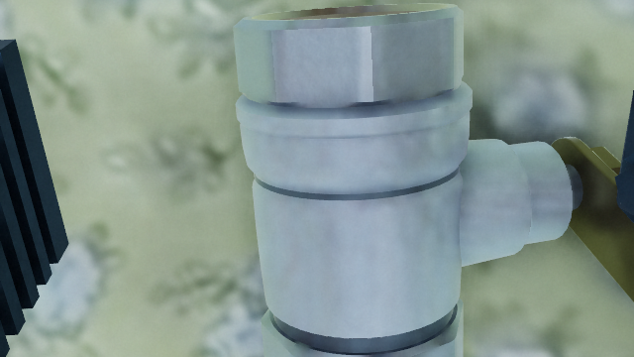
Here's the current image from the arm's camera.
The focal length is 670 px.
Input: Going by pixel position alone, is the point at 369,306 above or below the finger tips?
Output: below
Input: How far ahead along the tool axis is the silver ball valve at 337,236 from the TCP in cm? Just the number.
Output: 2.1
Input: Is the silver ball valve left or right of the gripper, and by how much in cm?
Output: right by 0.2
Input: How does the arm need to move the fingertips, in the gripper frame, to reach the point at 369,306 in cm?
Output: right by 0.7, down by 3.8 and forward by 1.8
